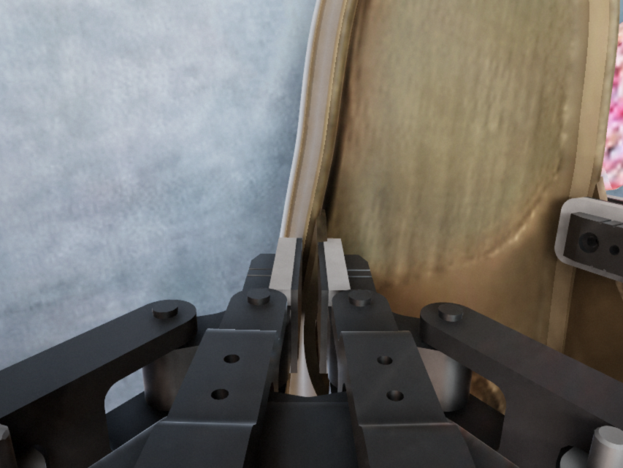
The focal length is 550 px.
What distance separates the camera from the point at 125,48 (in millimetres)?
189

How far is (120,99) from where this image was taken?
192 mm

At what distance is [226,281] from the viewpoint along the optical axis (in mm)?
220

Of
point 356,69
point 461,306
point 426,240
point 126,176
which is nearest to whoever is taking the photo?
point 461,306

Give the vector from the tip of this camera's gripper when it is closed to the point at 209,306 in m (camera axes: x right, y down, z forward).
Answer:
(-0.040, 0.016, 0.066)

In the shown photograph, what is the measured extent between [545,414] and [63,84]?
175mm

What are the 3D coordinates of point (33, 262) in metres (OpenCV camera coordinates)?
(-0.098, 0.010, 0.196)

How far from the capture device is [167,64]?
194 mm

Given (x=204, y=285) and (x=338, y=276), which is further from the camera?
(x=204, y=285)

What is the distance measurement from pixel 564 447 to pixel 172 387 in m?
0.072

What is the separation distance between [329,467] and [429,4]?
0.128 m

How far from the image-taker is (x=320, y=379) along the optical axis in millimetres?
134

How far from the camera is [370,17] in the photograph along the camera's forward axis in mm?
150

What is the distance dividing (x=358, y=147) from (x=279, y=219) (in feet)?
0.229

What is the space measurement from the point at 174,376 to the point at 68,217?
111 millimetres

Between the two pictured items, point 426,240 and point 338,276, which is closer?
point 338,276

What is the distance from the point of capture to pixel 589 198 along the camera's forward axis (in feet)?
0.568

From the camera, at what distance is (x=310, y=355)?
137 mm

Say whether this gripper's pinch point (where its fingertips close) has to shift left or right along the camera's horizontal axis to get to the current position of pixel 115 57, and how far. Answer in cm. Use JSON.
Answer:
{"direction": "left", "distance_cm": 6.7}

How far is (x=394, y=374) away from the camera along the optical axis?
8.2cm

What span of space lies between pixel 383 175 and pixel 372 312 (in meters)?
0.063

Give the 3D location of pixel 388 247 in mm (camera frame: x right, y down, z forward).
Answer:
(24, 4, 171)

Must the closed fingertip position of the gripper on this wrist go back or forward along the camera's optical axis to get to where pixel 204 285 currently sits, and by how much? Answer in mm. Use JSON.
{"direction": "forward", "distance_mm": 63}

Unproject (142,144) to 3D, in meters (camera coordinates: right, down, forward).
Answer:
(-0.061, -0.032, 0.198)

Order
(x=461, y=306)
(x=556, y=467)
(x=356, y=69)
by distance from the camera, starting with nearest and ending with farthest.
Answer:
(x=556, y=467)
(x=461, y=306)
(x=356, y=69)

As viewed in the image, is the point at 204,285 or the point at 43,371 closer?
the point at 43,371

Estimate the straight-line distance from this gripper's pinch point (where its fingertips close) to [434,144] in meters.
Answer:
0.056
